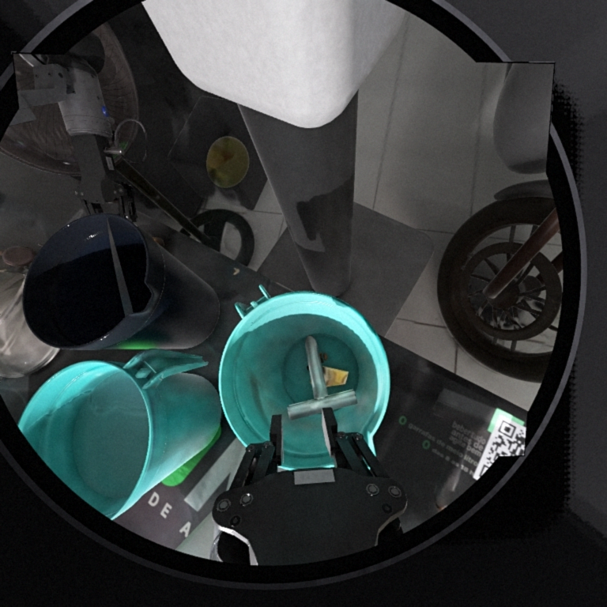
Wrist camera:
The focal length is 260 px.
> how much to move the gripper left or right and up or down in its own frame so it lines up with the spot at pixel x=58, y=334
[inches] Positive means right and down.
(-10.5, -1.0)
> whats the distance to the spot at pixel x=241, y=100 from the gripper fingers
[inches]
10.5
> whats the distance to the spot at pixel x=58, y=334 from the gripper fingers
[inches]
11.7
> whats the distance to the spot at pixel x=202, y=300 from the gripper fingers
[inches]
10.3
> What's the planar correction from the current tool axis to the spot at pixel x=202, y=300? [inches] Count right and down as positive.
(-5.3, -1.5)
